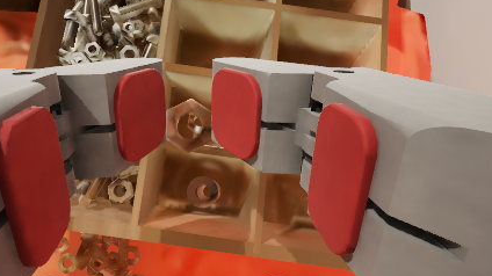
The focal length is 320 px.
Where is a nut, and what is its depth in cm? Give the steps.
Position in the image: (172, 124)
Endpoints: (189, 99), (189, 152)
Apparent size = 152 - 99 = 53 px
Real size: about 2.4 cm
Depth = focal length * real size / apparent size = 320 * 2.4 / 53 = 14.5 cm
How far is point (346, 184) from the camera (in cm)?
6.2
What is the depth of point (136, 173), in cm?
18.1
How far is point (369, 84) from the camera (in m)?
0.072
